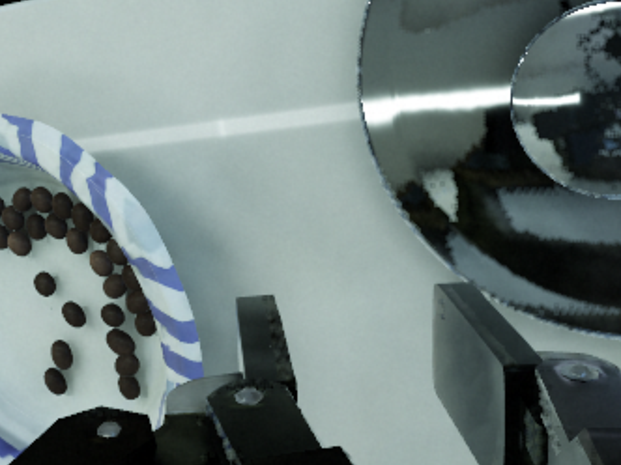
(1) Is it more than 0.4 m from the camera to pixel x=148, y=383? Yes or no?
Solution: no
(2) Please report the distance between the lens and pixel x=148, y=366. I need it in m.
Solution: 0.305 m
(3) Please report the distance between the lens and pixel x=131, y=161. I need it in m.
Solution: 0.287 m
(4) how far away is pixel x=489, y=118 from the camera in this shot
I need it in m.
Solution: 0.224 m
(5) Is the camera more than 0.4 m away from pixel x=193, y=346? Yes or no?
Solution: no
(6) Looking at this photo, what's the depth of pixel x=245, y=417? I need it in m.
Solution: 0.117 m
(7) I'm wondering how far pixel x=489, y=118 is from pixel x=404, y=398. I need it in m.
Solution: 0.095 m
